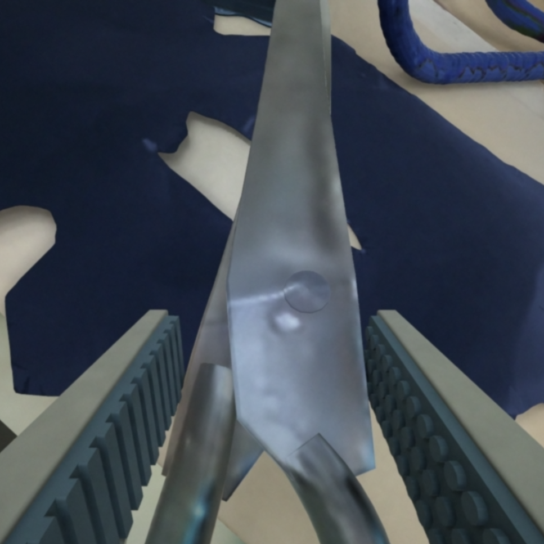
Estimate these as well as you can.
To reach the blue steam hose at column 455, row 69, the hand has to go right.
The distance separating the point at column 513, row 375 from the fingertips is 213 millimeters.
To point right at the point at column 541, row 24, I need to shift 242 millimeters right and 162 millimeters up.
Moving straight along its axis, the tool tip reaches the level of the blue steam hose at column 455, row 69 after 238 millimeters.
Relative to my fingers, the point at column 183, row 158 is on my left.
Only counting the approach direction, the point at column 183, row 158 is forward of the fingertip plane by 160 millimeters.
